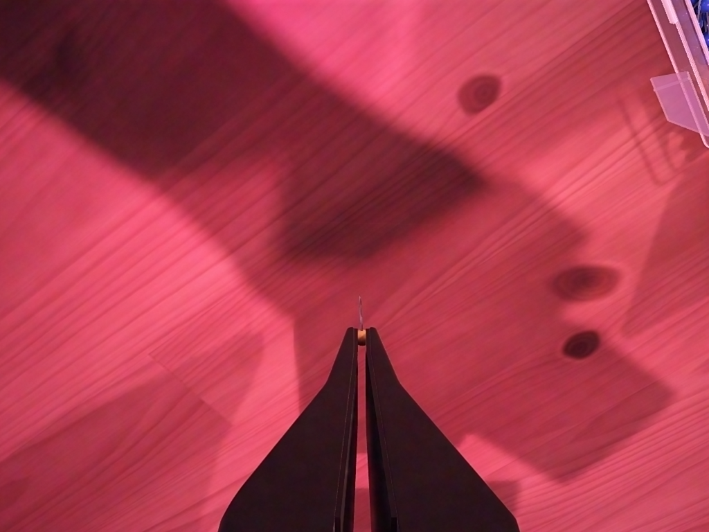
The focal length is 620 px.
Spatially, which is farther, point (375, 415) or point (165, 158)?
point (165, 158)

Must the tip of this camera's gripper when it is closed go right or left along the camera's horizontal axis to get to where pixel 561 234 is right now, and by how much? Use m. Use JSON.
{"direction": "right", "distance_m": 0.070}

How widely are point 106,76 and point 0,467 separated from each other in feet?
0.56

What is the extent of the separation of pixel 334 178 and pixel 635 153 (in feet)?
0.33

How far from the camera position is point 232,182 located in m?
0.20

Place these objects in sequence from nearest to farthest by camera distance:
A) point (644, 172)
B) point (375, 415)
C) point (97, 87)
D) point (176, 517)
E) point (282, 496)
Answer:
1. point (282, 496)
2. point (375, 415)
3. point (97, 87)
4. point (644, 172)
5. point (176, 517)

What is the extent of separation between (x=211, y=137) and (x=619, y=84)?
0.13 metres

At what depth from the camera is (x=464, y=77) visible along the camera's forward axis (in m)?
0.19

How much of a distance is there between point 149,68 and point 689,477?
0.926ft

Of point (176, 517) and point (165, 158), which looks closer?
point (165, 158)

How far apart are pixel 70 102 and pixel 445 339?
152mm

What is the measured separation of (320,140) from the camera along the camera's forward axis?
196 millimetres

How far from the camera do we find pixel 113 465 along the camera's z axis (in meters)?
0.26

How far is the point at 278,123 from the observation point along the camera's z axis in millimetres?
193

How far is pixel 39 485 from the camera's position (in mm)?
259

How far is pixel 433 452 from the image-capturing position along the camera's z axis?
124 millimetres

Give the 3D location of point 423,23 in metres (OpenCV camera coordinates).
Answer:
(0.020, -0.071, 0.181)

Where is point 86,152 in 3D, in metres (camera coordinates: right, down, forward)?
(-0.083, -0.035, 0.193)

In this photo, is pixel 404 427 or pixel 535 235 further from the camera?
pixel 535 235

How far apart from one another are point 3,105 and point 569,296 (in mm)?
200

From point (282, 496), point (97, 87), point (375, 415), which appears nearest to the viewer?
point (282, 496)

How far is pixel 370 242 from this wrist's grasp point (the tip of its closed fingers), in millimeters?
50

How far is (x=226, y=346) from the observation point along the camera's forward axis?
23.1 cm

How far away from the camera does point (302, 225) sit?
0.688ft

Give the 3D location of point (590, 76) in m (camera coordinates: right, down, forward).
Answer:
(0.073, -0.059, 0.192)

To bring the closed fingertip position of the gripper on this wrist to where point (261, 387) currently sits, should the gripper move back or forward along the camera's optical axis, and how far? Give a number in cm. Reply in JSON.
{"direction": "forward", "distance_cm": 6.6}

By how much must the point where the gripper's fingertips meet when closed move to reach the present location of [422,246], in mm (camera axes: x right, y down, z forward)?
(21, -29, 41)
